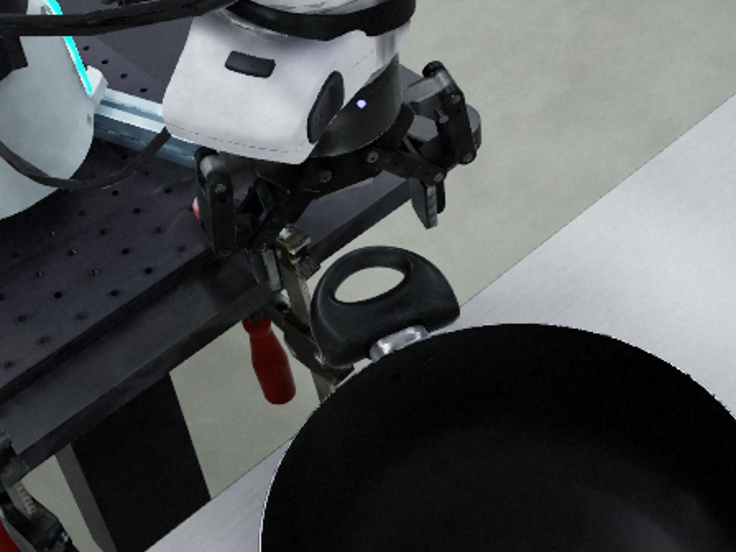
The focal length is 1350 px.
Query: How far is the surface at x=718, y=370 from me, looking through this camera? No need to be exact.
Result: I'd estimate 0.81 m.
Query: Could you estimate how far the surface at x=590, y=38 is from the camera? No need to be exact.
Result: 2.53 m.
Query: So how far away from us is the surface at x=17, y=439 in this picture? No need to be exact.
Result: Close to 0.79 m.
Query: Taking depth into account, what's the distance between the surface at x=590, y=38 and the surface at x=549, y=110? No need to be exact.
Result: About 0.23 m.
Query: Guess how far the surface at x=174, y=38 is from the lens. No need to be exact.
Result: It's about 1.04 m away.
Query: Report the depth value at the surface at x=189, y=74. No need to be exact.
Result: That's 0.56 m.
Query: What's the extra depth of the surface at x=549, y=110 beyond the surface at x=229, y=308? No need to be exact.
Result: About 1.56 m.
